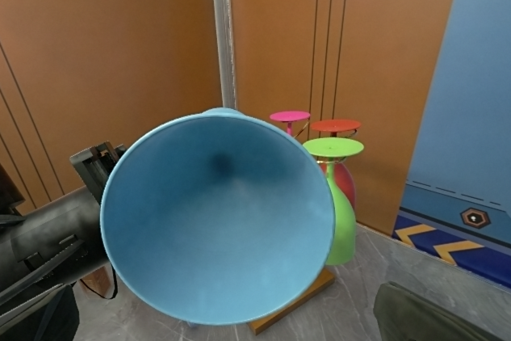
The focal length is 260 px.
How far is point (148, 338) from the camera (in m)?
0.48
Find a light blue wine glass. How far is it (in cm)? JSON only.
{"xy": [240, 233], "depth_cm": 15.6}
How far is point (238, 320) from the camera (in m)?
0.10
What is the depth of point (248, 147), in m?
0.17
